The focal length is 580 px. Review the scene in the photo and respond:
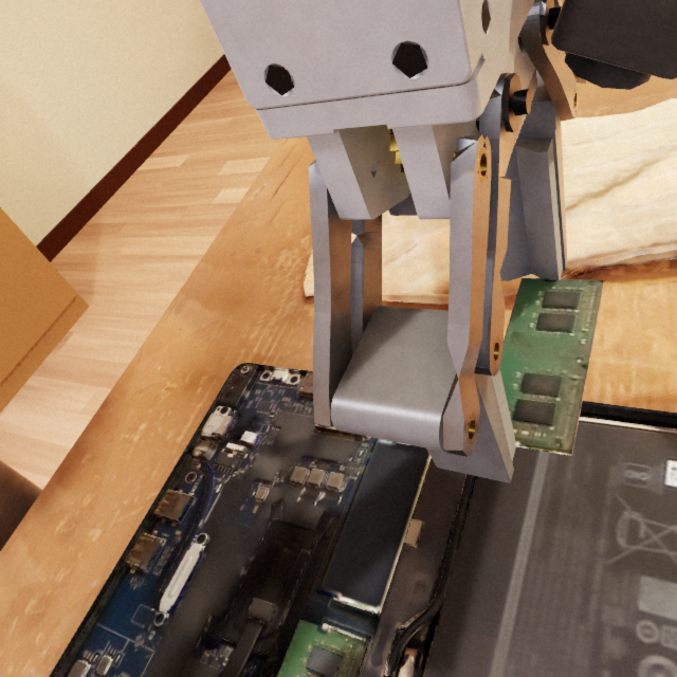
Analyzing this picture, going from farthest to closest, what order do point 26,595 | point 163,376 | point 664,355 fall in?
point 163,376 > point 26,595 > point 664,355

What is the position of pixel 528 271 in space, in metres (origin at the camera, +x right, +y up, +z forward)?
(0.071, 0.025, 0.218)

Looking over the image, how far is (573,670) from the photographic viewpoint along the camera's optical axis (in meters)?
0.178

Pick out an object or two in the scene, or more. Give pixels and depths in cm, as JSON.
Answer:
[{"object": "green ram module", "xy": [537, 364], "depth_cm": 18.9}]

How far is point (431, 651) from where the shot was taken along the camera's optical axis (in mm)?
195

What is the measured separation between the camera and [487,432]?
0.146 m

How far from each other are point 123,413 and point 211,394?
6.2 cm

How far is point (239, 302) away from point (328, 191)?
0.298 metres

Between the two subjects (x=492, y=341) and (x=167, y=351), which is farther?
(x=167, y=351)

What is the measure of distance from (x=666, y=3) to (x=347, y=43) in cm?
5.4

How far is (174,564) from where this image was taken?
0.257 meters

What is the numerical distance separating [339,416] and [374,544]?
133mm

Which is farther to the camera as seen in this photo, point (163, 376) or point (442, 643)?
point (163, 376)

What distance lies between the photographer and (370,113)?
0.093 meters

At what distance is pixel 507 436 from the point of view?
0.534 feet

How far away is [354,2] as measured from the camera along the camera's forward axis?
80 millimetres

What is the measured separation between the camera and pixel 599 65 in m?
0.108

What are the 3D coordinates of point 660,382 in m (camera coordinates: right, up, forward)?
(0.143, -0.019, 0.257)
